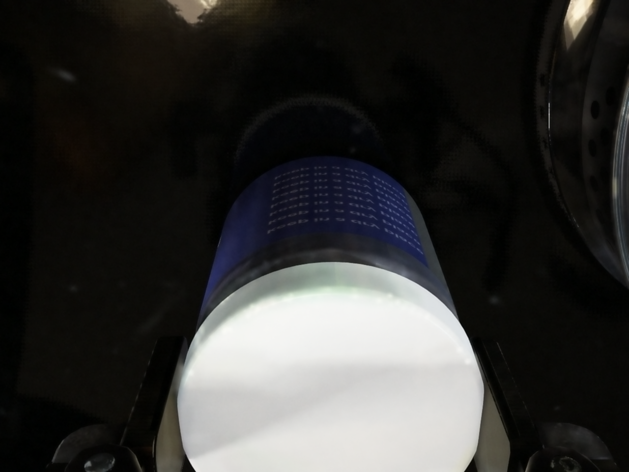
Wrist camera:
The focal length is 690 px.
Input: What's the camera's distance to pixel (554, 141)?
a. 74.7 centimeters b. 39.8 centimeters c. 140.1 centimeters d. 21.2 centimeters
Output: d
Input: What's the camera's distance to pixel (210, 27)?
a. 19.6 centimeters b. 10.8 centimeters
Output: a
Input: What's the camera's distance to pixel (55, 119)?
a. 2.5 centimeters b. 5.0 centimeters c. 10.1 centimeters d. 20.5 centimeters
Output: d
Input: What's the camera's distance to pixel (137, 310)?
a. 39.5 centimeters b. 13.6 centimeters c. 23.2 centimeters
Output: c
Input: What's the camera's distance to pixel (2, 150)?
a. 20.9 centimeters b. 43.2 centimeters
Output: a
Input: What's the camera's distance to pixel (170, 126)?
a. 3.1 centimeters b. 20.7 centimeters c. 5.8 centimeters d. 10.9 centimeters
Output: b
